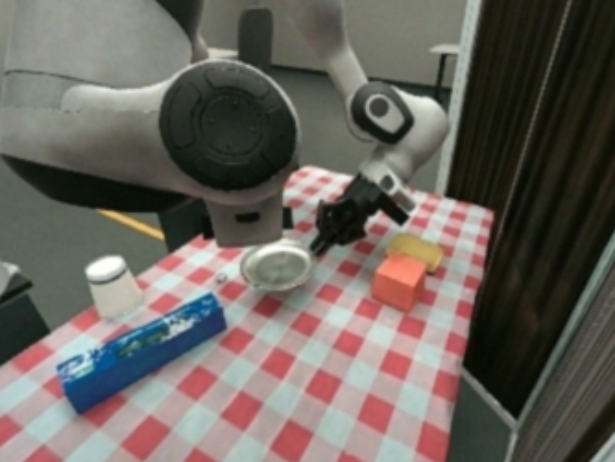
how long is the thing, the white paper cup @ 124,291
approx. 0.106 m
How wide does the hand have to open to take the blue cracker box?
approx. 0.068 m
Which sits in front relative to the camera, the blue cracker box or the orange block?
the blue cracker box
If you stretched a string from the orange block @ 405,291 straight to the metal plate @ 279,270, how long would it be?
approx. 0.227 m
